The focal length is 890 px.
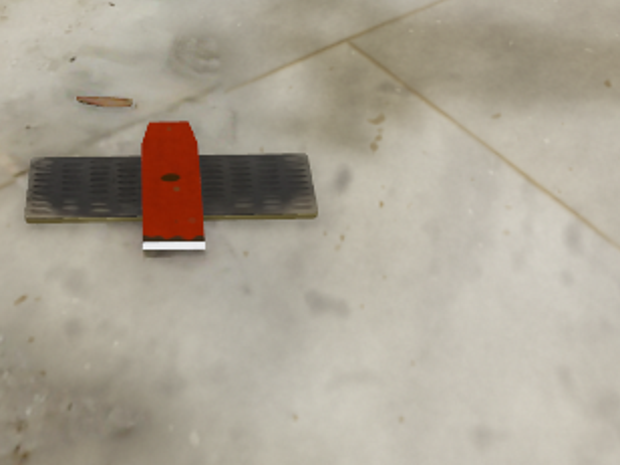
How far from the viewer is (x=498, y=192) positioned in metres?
0.55

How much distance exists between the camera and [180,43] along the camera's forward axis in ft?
2.02

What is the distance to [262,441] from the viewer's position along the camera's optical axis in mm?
413

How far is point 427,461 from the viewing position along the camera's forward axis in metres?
0.42

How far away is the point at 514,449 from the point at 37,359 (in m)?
0.23

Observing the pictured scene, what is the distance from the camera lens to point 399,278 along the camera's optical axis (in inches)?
19.36

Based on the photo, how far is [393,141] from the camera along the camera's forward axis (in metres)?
0.57

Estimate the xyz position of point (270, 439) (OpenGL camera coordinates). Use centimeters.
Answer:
(-1.9, -9.7, -41.4)

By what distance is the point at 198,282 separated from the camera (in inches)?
18.59

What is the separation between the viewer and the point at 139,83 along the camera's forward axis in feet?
1.90

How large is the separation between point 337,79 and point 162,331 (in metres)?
0.24

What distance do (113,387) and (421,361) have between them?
154 mm

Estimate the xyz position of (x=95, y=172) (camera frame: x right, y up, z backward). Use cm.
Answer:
(-12.6, 3.5, -51.2)
